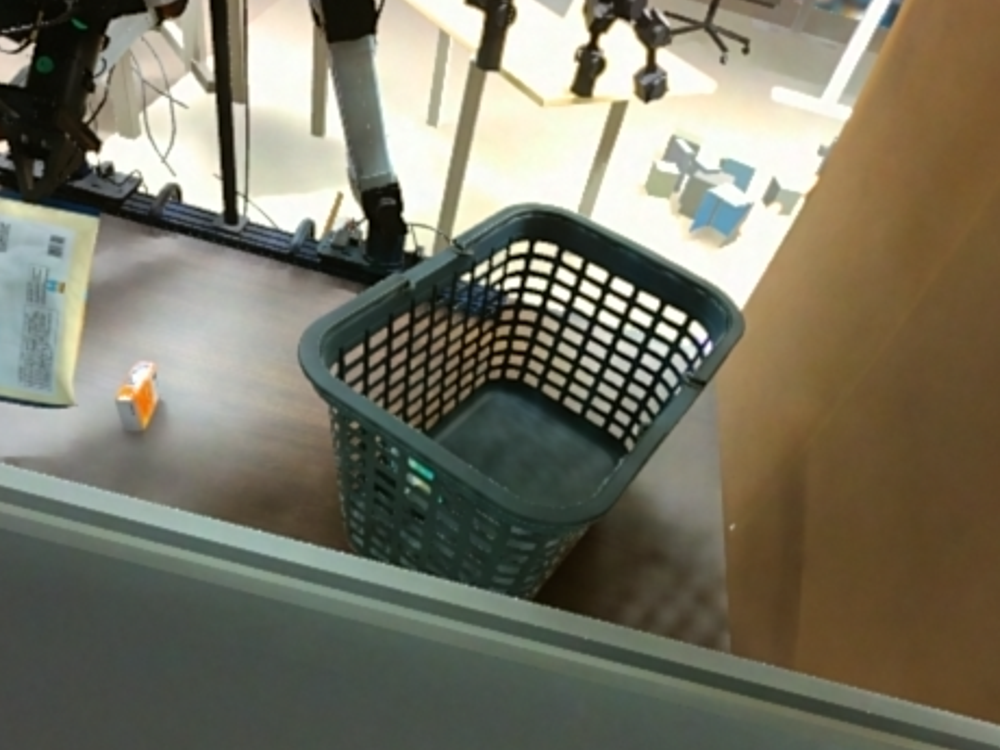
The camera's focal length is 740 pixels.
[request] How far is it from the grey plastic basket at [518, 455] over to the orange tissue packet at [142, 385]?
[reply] About 453 mm.
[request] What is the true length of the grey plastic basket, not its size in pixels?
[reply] About 462 mm.
